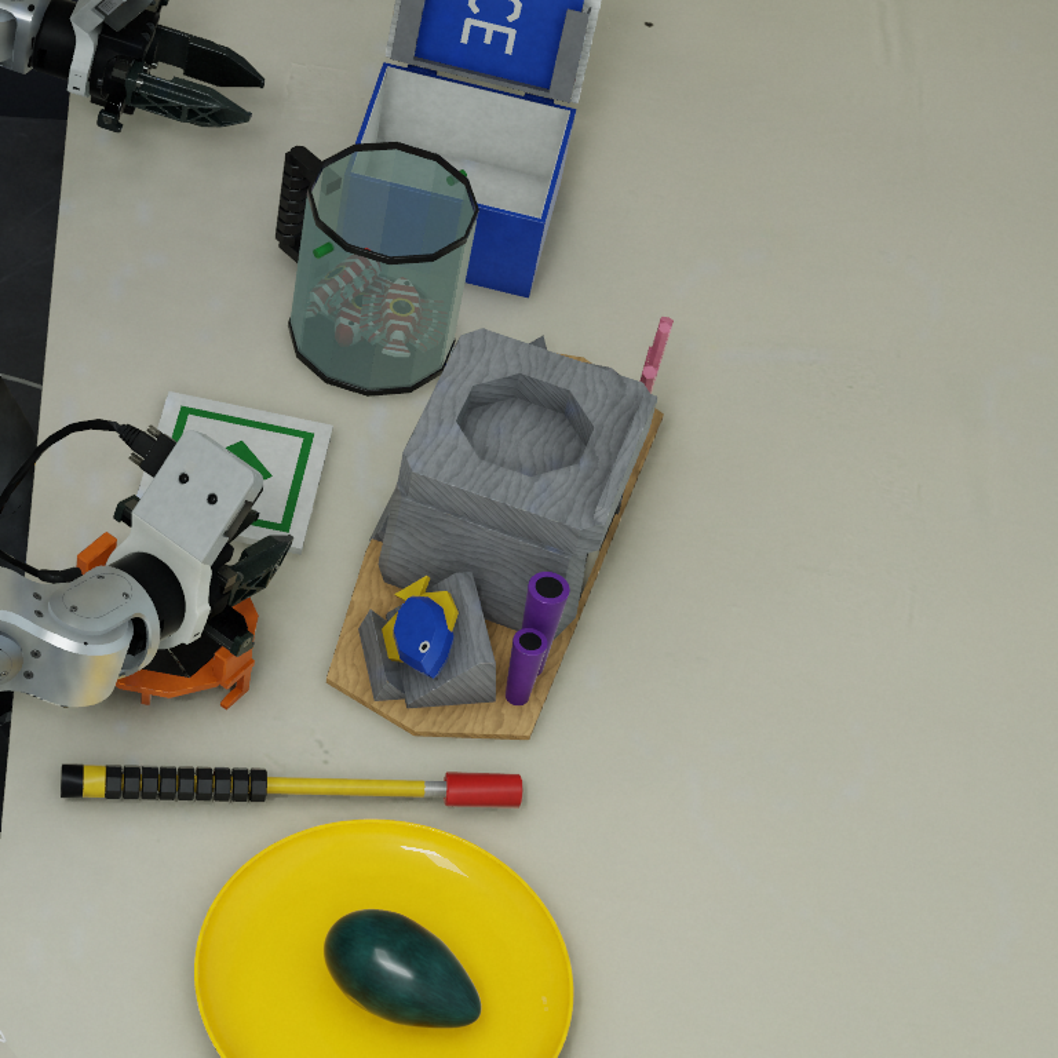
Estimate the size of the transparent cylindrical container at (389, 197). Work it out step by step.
Real size ~ 15.7 cm
Edges: (355, 392), (387, 142)
Size in pixels = sqrt((387 - 355)**2 + (392 - 142)**2) = 252 px
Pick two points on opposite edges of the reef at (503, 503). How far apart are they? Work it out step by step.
Real size ~ 24.9 cm
Edges: (409, 732), (566, 354)
Size in pixels = sqrt((566 - 409)**2 + (732 - 354)**2) = 409 px
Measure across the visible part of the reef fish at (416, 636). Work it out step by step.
Real size ~ 4.7 cm
Edges: (407, 664), (433, 592)
Size in pixels = sqrt((433 - 407)**2 + (664 - 592)**2) = 77 px
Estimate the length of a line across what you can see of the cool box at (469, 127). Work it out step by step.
Real size ~ 13.3 cm
Edges: (368, 105), (567, 149)
Size in pixels = sqrt((567 - 368)**2 + (149 - 105)**2) = 204 px
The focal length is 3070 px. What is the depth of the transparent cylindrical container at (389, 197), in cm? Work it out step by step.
Distance = focal length * real size / size in pixels = 3070 * 15.7 / 252 = 191.3 cm
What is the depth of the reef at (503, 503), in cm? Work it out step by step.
Distance = focal length * real size / size in pixels = 3070 * 24.9 / 409 = 186.9 cm
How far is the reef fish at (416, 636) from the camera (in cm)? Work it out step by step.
Distance = focal length * real size / size in pixels = 3070 * 4.7 / 77 = 187.4 cm
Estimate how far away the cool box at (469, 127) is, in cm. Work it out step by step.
Distance = focal length * real size / size in pixels = 3070 * 13.3 / 204 = 200.2 cm
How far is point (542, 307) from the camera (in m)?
2.01
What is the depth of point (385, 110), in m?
2.07
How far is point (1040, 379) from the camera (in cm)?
203.7
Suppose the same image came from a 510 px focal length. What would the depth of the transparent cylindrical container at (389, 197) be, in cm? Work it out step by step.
Distance = focal length * real size / size in pixels = 510 * 15.7 / 252 = 31.8 cm
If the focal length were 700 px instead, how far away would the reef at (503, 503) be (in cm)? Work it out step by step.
Distance = focal length * real size / size in pixels = 700 * 24.9 / 409 = 42.6 cm
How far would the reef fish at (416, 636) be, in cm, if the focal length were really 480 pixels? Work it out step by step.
Distance = focal length * real size / size in pixels = 480 * 4.7 / 77 = 29.3 cm
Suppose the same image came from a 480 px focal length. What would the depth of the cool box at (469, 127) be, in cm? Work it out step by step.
Distance = focal length * real size / size in pixels = 480 * 13.3 / 204 = 31.3 cm
